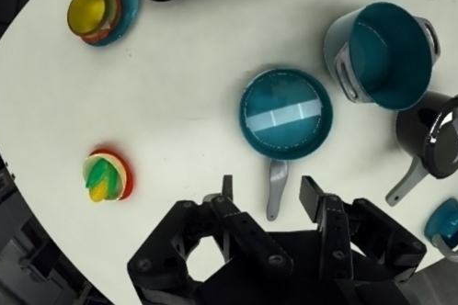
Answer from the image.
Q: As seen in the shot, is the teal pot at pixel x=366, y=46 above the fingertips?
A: Yes.
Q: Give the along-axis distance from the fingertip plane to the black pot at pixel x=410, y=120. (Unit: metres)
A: 0.060 metres.
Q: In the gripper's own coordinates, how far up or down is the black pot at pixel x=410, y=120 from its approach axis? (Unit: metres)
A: Up: 0.059 metres.
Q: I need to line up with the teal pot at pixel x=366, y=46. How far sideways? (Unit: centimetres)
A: Right: 14.9 centimetres.
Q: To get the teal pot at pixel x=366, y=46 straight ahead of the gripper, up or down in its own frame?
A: Up.
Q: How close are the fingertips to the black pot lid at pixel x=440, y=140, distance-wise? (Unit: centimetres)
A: 22.9 centimetres.
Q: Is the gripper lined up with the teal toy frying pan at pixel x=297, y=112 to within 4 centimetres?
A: No.
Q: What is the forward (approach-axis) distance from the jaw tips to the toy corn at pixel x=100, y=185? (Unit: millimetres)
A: 96 millimetres.
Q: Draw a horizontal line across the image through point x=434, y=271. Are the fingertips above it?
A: Yes.
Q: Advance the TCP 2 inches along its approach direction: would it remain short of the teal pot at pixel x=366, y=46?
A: Yes.
